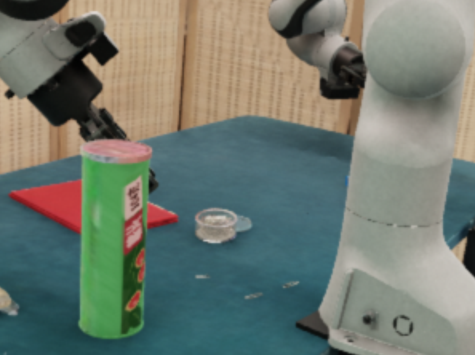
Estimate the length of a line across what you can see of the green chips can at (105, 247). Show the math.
Actual span ~ 6.4 cm
Endpoints: (81, 247), (145, 249)
Span in the image = sqrt((145 - 81)**2 + (249 - 247)**2) = 64 px
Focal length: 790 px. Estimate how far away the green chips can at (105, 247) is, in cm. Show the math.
Depth = focal length * actual span / span in the image = 790 * 6.4 / 64 = 79.0 cm
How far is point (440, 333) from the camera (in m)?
0.837
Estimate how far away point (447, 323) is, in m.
0.832
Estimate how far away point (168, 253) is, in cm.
108.1
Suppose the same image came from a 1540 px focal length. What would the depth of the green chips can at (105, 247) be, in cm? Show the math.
Depth = focal length * actual span / span in the image = 1540 * 6.4 / 64 = 154.0 cm
